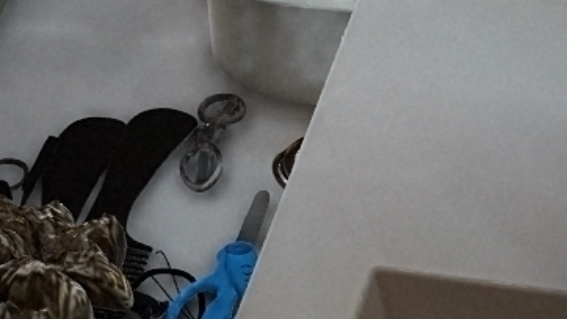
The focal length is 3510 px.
Prompt: Estimate the camera's range to the spot at (x=133, y=11).
Response: approx. 2.04 metres

Prompt: How far does the blue scissors at (x=234, y=263) lie from the point of view of this shot?
Response: approx. 1.85 metres

Prompt: what is distance of the brown patterned scrunchie at (x=52, y=283) to the camera
Response: approx. 1.78 metres

